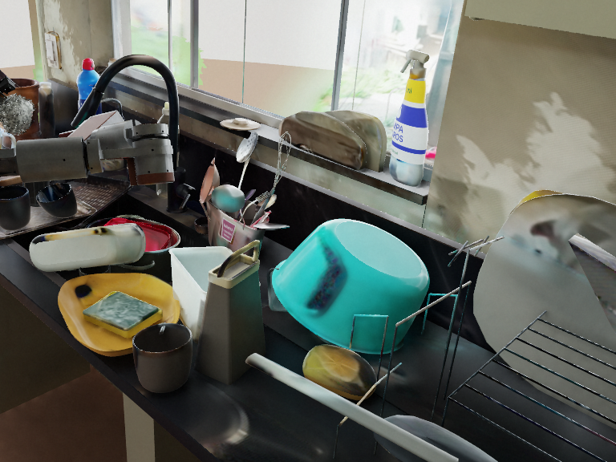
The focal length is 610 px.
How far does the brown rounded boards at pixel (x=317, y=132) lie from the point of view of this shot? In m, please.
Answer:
1.31 meters
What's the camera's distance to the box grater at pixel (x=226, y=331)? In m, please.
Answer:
0.95 meters
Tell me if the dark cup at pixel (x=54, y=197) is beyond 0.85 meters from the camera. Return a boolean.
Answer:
true
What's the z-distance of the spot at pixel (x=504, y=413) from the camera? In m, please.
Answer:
0.97 meters
